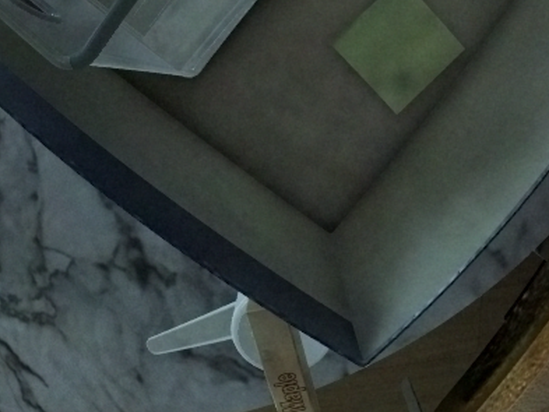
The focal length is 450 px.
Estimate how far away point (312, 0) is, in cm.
20.2
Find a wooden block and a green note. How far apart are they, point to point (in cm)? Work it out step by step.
Wooden block: pixel (294, 381), depth ≈ 15.8 cm
Green note: pixel (401, 23), depth ≈ 20.4 cm
Offset in the image plane ≈ 16.0 cm
Depth offset = 20.4 - 15.8 = 4.6 cm
Straight-line distance = √(offset in the image plane² + depth offset²) = √(16.0² + 4.6²) = 16.6 cm
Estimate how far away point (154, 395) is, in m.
0.237
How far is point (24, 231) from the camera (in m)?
0.216
